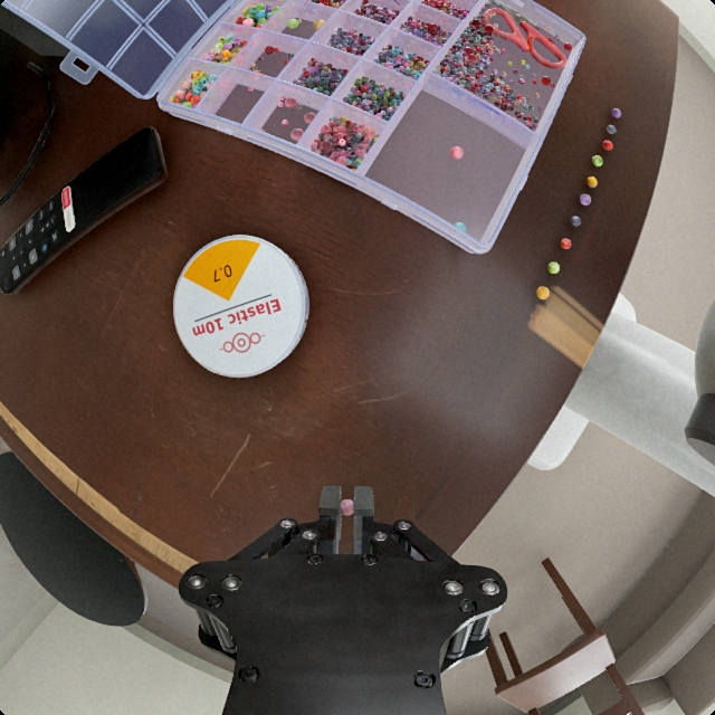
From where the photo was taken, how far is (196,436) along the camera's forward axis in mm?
176

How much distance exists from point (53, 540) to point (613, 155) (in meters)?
0.989

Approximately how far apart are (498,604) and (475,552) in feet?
4.055

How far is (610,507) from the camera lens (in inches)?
40.88

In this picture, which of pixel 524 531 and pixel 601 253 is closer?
pixel 601 253

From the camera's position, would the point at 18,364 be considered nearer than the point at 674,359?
Yes

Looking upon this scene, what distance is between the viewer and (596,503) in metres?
1.032

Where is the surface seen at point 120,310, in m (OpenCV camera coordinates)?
(-0.136, -0.027, 0.165)

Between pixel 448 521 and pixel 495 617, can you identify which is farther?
pixel 495 617

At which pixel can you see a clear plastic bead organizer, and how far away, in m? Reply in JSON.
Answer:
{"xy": [241, 94], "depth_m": 0.144}

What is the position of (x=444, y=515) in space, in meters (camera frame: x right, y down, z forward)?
(0.050, 0.092, 0.183)

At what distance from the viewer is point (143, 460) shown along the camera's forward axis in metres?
0.179

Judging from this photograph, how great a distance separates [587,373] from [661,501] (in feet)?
4.563

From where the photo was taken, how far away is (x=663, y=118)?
14.0 cm

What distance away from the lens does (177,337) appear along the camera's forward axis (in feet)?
0.549

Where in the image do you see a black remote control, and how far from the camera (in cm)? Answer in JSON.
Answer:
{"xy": [58, 229], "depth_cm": 14.3}

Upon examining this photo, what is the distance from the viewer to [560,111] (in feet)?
0.476

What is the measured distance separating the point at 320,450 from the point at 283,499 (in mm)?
39

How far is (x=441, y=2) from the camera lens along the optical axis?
0.421 feet

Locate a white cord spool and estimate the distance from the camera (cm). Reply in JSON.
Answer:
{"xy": [256, 299], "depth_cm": 15.1}
